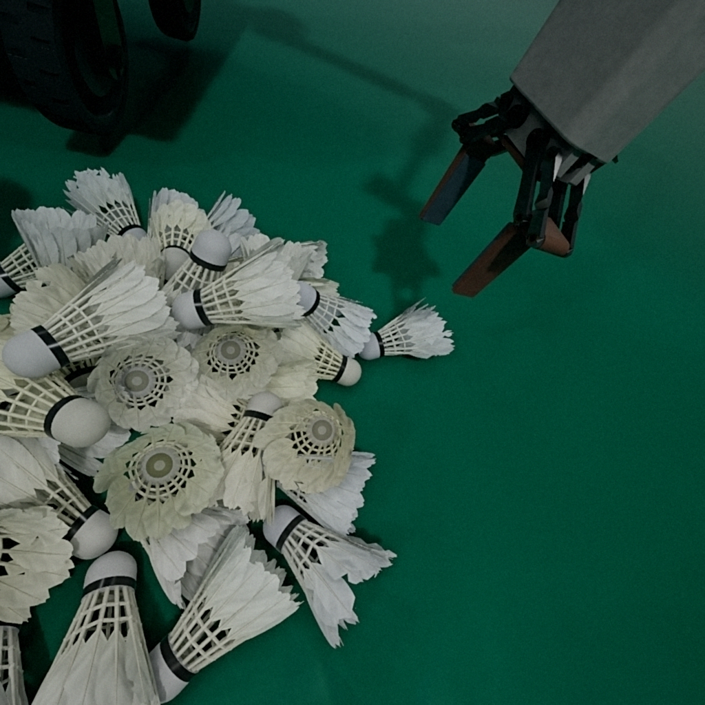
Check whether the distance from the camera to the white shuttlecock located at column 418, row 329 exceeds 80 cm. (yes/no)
No.
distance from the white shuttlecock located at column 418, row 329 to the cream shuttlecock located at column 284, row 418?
16.6 cm.
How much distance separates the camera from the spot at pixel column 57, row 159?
44.7 cm.
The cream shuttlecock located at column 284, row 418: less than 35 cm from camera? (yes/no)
Yes.
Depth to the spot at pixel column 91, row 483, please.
26.0 cm.
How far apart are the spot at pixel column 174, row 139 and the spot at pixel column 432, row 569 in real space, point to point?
60.7 cm.
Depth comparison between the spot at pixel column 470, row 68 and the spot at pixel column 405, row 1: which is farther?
The spot at pixel column 405, row 1.
